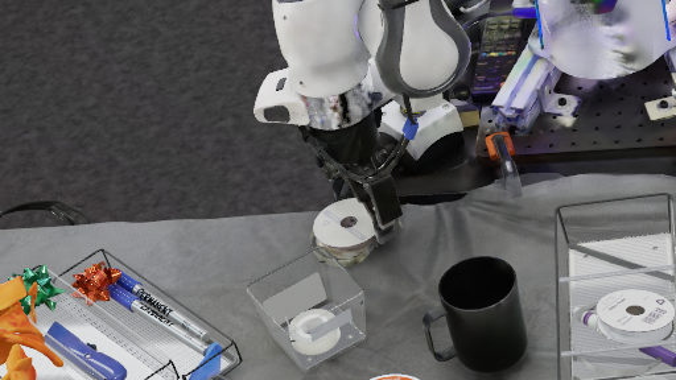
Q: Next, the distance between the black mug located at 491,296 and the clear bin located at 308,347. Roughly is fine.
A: Straight line: 0.2 m.
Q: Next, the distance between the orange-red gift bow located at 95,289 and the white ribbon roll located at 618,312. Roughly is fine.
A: Straight line: 0.6 m.
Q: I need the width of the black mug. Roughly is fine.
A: Looks like 0.1 m.
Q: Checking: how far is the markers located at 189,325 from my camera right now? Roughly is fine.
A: It's 2.8 m away.
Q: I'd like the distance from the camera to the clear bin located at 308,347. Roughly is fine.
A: About 2.7 m from the camera.
